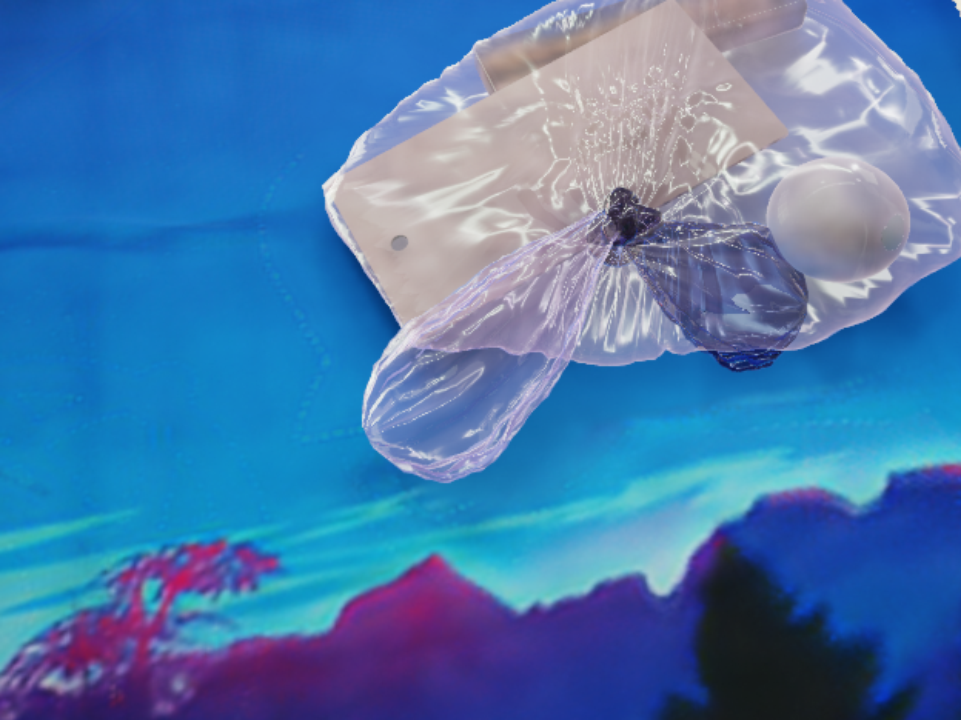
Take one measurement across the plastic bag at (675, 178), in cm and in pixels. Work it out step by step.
Actual size ≈ 25.9 cm
Endpoints: (376, 287), (925, 89)
Size in pixels = √((925 − 376)² + (287 − 89)²) = 584 px
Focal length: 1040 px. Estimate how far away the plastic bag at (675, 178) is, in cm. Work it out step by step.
Distance from the camera = focal length × actual size ÷ size in pixels = 1040 × 25.9 ÷ 584 = 46.1 cm
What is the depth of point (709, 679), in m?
0.404
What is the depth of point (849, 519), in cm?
43.3
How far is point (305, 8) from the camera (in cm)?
56.8
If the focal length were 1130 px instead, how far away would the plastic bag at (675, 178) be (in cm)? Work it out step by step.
Distance from the camera = focal length × actual size ÷ size in pixels = 1130 × 25.9 ÷ 584 = 50.1 cm
